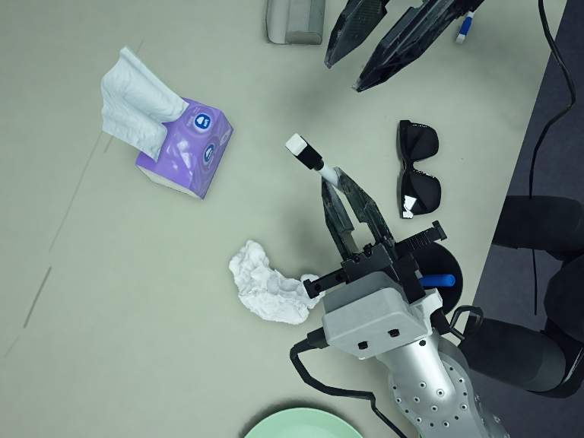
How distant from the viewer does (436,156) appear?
0.49m

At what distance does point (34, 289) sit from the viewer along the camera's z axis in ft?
1.68

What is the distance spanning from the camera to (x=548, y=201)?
0.60m

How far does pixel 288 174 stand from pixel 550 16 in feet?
1.50

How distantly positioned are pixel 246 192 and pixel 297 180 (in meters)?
0.08

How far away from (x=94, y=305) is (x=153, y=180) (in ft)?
0.65

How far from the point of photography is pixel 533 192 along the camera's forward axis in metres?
1.23

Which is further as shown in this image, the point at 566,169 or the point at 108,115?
the point at 566,169

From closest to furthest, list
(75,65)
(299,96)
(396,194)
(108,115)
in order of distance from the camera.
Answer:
(108,115), (396,194), (299,96), (75,65)

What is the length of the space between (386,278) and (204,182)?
363 millimetres

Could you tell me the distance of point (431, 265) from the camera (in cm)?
40.3

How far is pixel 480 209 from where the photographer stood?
1.559 ft

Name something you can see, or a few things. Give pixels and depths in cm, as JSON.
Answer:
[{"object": "black sunglasses", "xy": [415, 144], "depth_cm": 48.7}, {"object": "crumpled white tissue", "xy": [253, 277], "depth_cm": 43.2}, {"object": "grey open glasses case", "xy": [309, 28], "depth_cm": 52.0}, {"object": "purple tissue pack", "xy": [149, 112], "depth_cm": 45.3}]

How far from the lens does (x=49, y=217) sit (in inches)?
20.99

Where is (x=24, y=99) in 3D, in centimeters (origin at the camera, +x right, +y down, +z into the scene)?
(-44.4, -19.8, 57.9)

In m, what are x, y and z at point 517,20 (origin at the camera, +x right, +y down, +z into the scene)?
(0.339, -0.299, 0.524)

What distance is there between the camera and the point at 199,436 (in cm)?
45.3

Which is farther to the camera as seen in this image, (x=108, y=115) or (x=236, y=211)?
(x=236, y=211)
